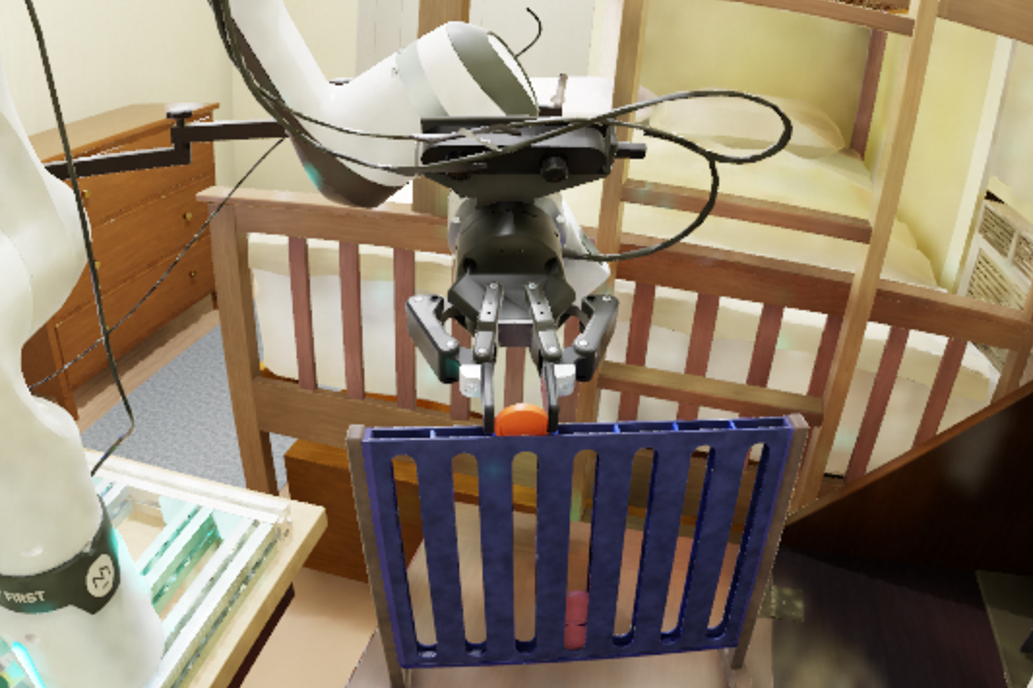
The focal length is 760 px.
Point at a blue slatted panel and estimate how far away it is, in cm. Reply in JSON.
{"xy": [749, 572], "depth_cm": 51.1}
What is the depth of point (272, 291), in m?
1.32
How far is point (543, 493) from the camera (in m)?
0.45
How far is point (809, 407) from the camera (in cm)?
116.1
